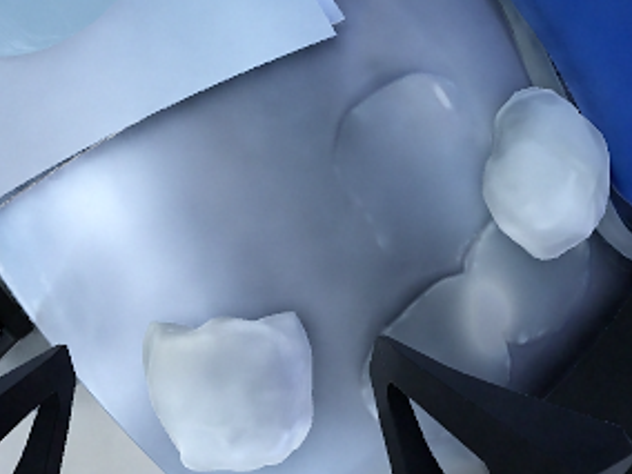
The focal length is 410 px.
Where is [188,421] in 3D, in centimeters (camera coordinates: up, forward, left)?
(-8.4, 16.7, 5.4)

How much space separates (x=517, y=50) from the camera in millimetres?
228

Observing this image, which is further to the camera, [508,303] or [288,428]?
[508,303]

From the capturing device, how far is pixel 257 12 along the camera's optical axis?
0.189 m

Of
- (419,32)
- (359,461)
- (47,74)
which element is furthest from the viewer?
(359,461)

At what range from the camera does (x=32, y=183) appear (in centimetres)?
17.8

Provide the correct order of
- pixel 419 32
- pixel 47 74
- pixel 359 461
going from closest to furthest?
1. pixel 47 74
2. pixel 419 32
3. pixel 359 461

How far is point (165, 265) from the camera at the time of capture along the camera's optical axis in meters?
0.200

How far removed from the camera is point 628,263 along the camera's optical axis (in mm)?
266

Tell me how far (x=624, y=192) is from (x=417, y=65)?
6.84 inches

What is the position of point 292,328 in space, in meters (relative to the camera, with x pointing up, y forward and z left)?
(-0.044, 0.197, 0.011)

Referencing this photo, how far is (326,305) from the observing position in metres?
0.218

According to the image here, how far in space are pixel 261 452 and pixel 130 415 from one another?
0.275 ft

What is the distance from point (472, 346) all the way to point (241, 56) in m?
0.211

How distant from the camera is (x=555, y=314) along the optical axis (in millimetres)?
252

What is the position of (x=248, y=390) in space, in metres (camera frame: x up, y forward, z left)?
(-0.067, 0.171, 0.028)

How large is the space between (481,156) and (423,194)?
0.149 feet

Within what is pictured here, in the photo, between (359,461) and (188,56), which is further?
(359,461)

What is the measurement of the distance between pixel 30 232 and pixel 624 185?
0.373m

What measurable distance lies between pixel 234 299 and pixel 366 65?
0.143 m

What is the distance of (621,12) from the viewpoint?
0.149 meters

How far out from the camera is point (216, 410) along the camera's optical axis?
6.51 inches
